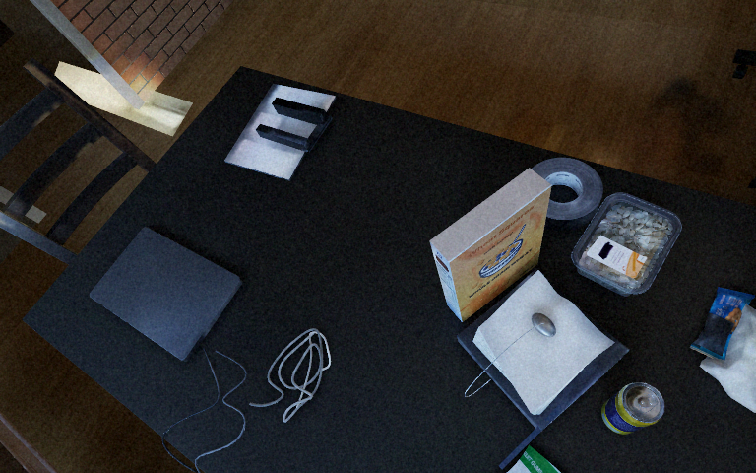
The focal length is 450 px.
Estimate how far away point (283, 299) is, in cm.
101.1
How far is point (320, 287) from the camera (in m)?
1.004
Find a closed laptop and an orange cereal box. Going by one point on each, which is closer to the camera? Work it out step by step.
Closed laptop: at (165, 300), depth ≈ 106.0 cm
Orange cereal box: at (484, 235), depth ≈ 65.9 cm
Depths: 65.9 < 106.0
Closer: orange cereal box
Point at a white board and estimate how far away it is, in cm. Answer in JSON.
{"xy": [290, 129], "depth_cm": 125.3}
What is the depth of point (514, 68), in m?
2.165
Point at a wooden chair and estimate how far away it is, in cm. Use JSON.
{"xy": [110, 178], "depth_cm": 140.5}
